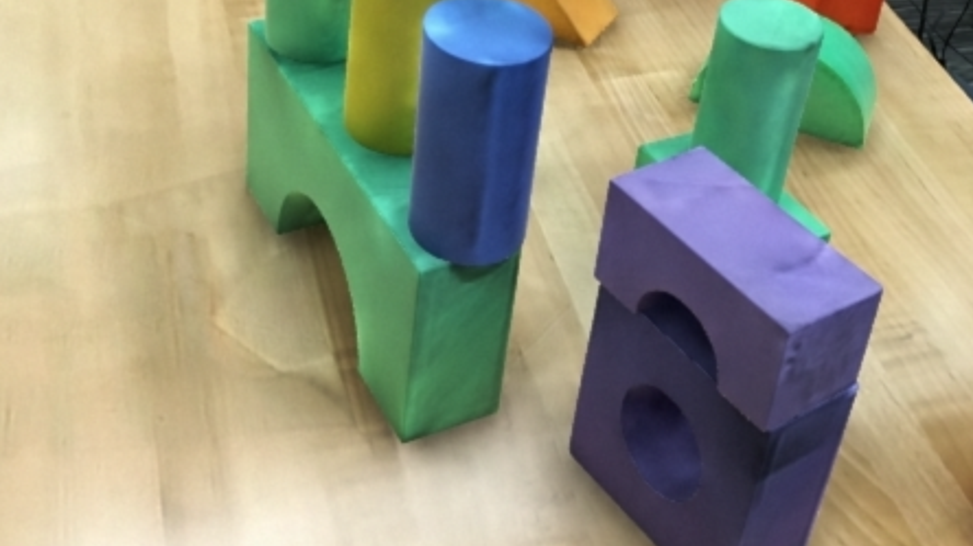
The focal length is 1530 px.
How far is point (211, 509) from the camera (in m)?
0.475
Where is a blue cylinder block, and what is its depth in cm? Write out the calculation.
Position in the image: (500, 62)
Edges: (416, 123), (538, 136)
Size in pixels = √((538 - 416)² + (136 - 123)²) = 123 px
True size ≈ 3.6 cm
Distance = focal length · true size / size in pixels = 1530 · 3.6 / 123 = 44.8 cm
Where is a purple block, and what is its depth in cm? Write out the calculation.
Position in the image: (719, 498)
Edges: (574, 413), (823, 495)
Size in pixels = √((823 - 574)² + (495 - 413)²) = 262 px
True size ≈ 8.4 cm
Distance = focal length · true size / size in pixels = 1530 · 8.4 / 262 = 49.1 cm
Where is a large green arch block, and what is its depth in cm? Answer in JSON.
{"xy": [413, 336], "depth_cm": 47.9}
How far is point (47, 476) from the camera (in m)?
0.478
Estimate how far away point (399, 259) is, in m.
0.476
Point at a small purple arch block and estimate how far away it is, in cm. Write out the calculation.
Position in the image: (794, 290)
Edges: (620, 175), (852, 385)
Size in pixels = √((852 - 620)² + (385 - 175)²) = 313 px
True size ≈ 8.9 cm
Distance = focal length · true size / size in pixels = 1530 · 8.9 / 313 = 43.5 cm
